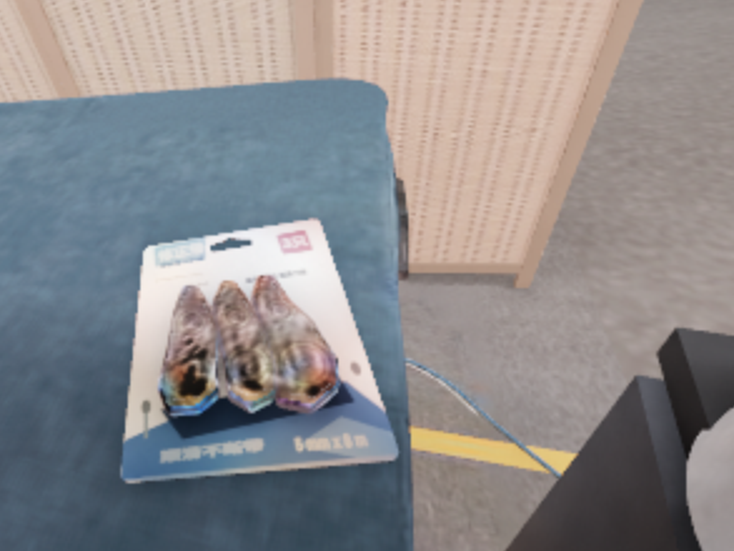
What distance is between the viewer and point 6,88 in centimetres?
79.6

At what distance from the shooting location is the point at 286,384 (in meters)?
0.217

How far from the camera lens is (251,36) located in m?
0.820

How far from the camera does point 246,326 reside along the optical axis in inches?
9.37

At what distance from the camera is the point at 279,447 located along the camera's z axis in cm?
20.9

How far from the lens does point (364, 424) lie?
0.735 feet

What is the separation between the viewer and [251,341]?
23.2cm

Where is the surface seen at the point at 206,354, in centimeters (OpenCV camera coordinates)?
(-8.9, 4.1, 22.3)

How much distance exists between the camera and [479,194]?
1.130 metres

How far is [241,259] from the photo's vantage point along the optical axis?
0.967 feet

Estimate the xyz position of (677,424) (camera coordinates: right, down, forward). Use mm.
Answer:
(109, 61, 251)

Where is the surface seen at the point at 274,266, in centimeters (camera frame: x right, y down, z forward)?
(-7.1, -0.5, 29.2)
